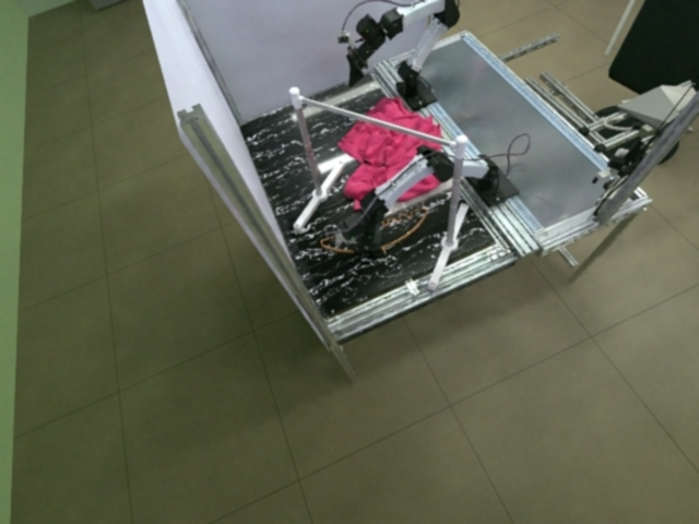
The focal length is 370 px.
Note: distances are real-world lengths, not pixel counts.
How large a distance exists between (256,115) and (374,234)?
1.05 meters

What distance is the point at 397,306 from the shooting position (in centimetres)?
131.7

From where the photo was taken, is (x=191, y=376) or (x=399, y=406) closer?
(x=399, y=406)

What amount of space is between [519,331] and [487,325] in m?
0.16

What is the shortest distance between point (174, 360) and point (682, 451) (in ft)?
8.19

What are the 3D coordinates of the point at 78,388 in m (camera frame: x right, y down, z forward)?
(-1.536, 0.714, 2.105)

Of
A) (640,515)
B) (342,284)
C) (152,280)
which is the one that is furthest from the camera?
(152,280)

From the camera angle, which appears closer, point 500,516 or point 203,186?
point 500,516

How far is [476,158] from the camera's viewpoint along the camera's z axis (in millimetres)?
1259

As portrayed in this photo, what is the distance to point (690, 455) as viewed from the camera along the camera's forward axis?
1601mm

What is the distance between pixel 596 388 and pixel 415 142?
1436mm

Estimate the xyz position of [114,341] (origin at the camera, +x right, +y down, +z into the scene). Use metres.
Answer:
(-1.400, 0.471, 2.213)

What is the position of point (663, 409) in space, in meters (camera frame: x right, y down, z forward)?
(1.428, 0.673, 1.692)

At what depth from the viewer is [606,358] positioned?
1.82 meters

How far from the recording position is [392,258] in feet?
4.51

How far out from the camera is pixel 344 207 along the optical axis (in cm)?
150.9

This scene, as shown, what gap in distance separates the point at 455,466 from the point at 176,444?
1381 mm

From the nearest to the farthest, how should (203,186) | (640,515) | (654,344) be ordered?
(640,515) → (654,344) → (203,186)

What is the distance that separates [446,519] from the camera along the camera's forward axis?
5.276 feet

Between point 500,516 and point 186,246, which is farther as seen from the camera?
point 186,246

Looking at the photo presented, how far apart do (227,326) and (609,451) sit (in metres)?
1.98

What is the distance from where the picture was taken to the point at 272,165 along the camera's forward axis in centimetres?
167.0

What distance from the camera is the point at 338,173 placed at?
1.57 m
